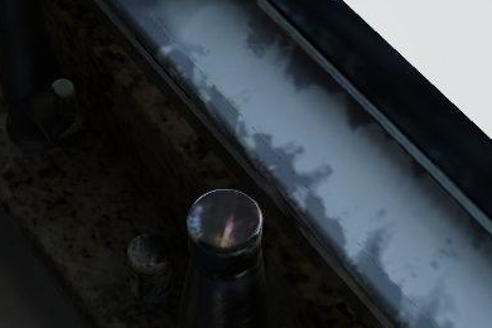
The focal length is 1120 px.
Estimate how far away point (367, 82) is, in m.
0.75
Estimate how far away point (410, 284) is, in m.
0.69
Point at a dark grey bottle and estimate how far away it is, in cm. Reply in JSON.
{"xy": [221, 254], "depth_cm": 70.6}
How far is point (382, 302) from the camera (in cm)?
67.9
